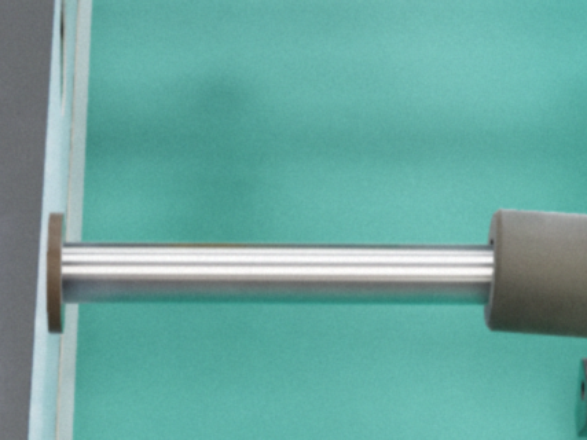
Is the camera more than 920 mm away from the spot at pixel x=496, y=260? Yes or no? No.
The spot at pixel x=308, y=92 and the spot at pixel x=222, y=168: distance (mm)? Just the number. 46
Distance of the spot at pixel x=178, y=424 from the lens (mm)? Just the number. 668
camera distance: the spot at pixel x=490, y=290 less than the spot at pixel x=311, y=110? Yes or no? Yes.
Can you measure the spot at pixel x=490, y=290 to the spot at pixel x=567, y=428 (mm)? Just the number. 85
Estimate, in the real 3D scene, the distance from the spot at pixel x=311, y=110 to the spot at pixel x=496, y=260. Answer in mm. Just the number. 179
